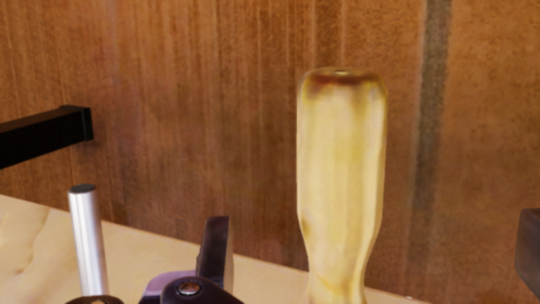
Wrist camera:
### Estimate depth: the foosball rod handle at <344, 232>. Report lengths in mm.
208 millimeters

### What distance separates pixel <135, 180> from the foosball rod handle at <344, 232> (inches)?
49.7 inches

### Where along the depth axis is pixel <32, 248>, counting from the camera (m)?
0.614 meters

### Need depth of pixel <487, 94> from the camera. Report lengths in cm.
94.3 centimeters

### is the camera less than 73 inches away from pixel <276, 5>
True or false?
true

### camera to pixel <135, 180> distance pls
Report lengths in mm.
1409 millimeters

